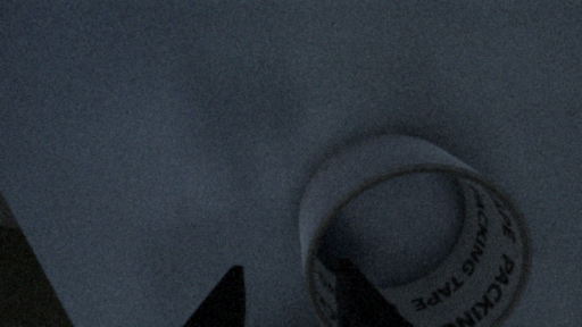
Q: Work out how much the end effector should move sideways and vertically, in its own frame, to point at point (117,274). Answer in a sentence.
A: The in-plane displacement from the gripper axis to point (117,274) amounts to 85 mm to the left and 56 mm down.
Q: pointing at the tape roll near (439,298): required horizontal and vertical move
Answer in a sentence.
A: I'd say 69 mm to the right and 55 mm down.
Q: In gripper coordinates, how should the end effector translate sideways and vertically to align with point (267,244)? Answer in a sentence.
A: To center point (267,244) on the tool axis, the gripper moves 10 mm to the left and 41 mm down.
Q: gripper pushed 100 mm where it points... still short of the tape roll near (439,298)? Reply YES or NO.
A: NO
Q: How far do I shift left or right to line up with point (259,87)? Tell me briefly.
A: Around 12 mm to the left.
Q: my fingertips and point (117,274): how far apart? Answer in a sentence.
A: The gap is 119 mm.
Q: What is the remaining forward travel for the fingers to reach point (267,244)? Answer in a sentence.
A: That'd be 65 mm.
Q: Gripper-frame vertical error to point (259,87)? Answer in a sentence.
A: The gripper's vertical error to point (259,87), expressed in its own frame, is 33 mm up.
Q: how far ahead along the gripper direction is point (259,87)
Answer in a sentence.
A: Point (259,87) is 79 mm ahead.
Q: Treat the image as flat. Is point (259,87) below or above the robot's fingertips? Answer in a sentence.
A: Point (259,87) appears above the robot's fingertips in the image.
